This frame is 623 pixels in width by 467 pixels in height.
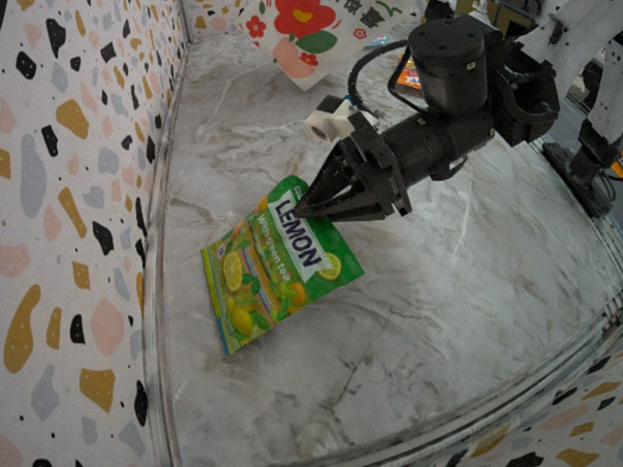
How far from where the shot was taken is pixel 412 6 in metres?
0.42

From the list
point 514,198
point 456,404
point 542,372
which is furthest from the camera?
point 514,198

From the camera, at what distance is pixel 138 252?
340 mm

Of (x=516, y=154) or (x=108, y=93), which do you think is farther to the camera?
(x=516, y=154)

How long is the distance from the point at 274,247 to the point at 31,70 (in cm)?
27.4

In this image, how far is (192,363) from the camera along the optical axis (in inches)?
10.28

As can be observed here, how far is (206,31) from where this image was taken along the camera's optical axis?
0.83 m

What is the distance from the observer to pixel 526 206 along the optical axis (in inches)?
15.49

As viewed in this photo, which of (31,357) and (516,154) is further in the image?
(516,154)

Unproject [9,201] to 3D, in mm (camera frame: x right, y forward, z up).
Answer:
(-199, 121, 21)

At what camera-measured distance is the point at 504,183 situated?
420 mm

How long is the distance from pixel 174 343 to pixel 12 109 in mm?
265

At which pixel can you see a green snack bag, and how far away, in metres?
(261, 293), 0.258 metres

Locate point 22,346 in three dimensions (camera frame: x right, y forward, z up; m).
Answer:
(-0.176, 0.108, -0.069)

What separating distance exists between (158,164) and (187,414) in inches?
15.15

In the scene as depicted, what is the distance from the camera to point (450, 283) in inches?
12.51

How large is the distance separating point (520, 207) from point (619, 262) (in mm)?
263

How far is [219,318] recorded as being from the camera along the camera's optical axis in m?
0.28
